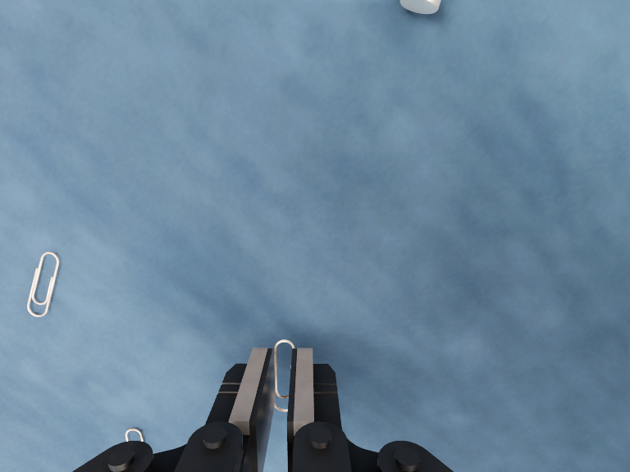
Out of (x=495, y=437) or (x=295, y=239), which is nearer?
(x=295, y=239)

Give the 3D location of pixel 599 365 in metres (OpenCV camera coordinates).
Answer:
(0.112, 0.051, 0.153)

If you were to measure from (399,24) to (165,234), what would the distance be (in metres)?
0.11

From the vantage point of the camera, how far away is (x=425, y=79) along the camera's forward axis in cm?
12.7

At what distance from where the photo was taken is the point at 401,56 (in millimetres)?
125

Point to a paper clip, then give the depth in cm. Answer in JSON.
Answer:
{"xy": [55, 274], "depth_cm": 14.3}

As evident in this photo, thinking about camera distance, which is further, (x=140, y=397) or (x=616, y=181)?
(x=140, y=397)

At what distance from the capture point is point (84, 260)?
0.468 ft

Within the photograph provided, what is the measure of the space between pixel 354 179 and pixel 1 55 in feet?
0.40

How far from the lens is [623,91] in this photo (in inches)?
5.01

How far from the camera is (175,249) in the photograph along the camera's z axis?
0.464 feet

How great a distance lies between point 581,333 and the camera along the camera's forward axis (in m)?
0.15

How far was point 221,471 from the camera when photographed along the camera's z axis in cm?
7.8

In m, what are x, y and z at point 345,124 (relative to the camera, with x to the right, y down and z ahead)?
(0.010, -0.037, 0.130)

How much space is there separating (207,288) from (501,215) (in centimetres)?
11.0

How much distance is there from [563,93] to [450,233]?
58 millimetres

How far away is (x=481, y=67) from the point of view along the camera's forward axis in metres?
0.13
